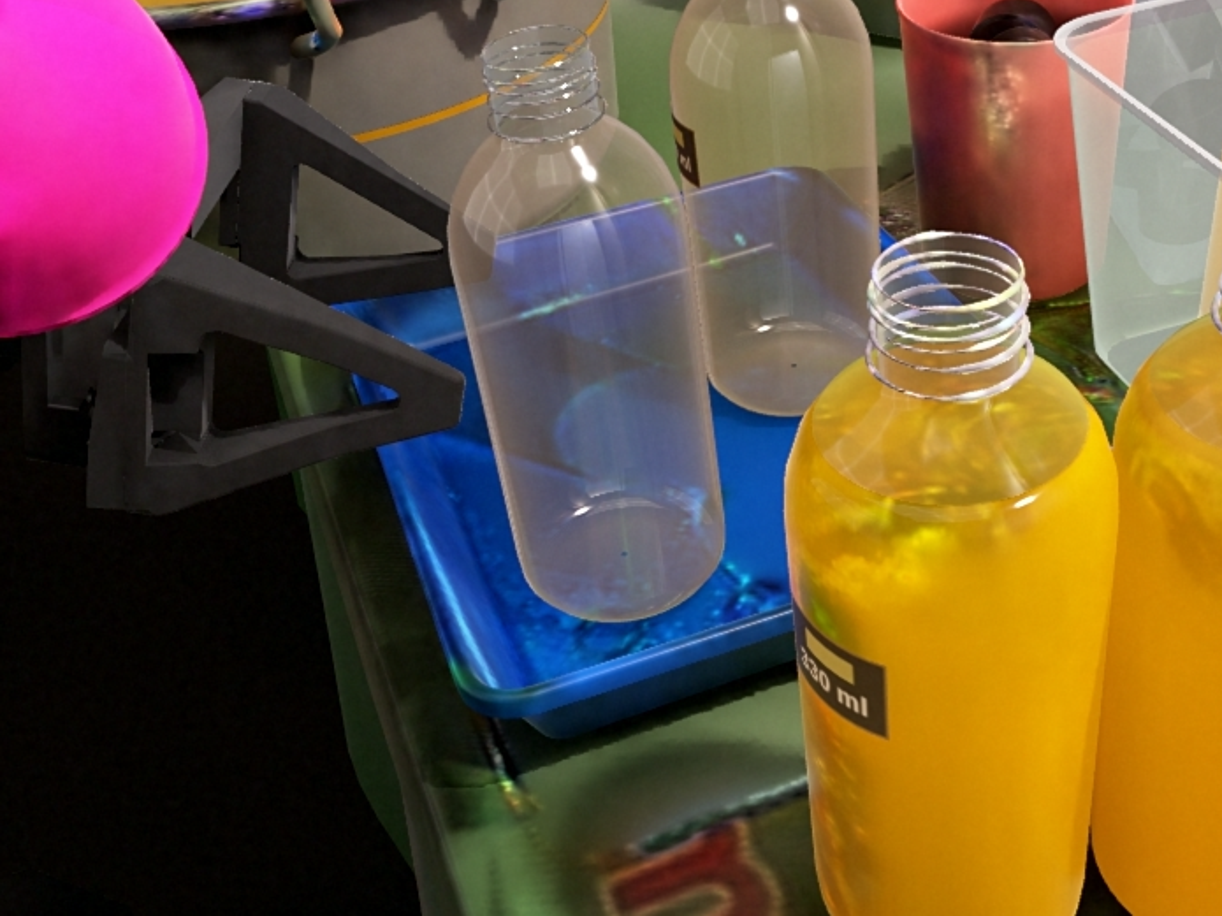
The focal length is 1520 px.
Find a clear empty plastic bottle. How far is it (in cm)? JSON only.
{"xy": [588, 392], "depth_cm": 38.1}
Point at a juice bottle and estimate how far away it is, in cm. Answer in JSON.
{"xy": [936, 735], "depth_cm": 28.5}
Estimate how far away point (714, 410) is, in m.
0.515
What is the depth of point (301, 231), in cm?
57.6
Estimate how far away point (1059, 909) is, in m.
0.327
